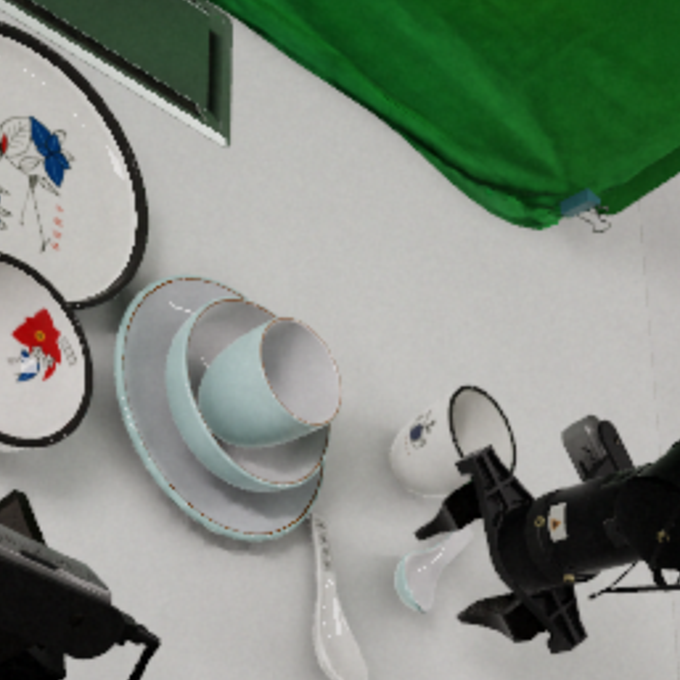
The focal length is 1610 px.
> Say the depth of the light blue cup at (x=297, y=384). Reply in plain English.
Approximately 1054mm.
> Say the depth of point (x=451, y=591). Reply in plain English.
Approximately 1185mm.
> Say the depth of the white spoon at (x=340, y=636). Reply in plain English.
Approximately 1061mm.
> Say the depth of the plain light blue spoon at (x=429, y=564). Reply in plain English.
Approximately 1166mm.
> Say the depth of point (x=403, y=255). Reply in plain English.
Approximately 1302mm.
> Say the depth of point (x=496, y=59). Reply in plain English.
Approximately 1309mm.
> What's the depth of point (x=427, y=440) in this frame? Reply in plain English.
Looks like 1146mm.
